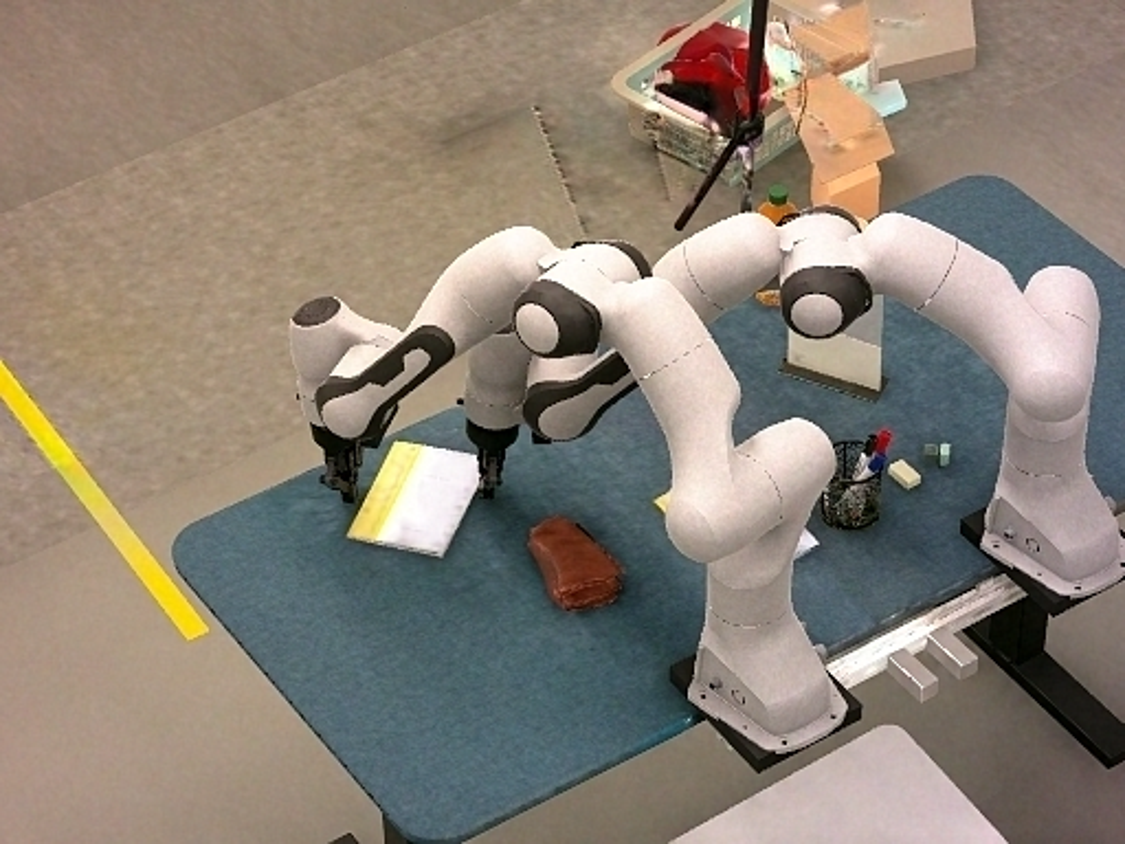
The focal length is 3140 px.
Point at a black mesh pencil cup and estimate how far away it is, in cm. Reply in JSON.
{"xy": [864, 519], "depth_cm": 442.5}
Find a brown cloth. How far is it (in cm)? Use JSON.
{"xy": [570, 548], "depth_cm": 439.4}
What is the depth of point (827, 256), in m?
4.101
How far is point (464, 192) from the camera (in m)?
6.237
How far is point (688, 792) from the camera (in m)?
5.061
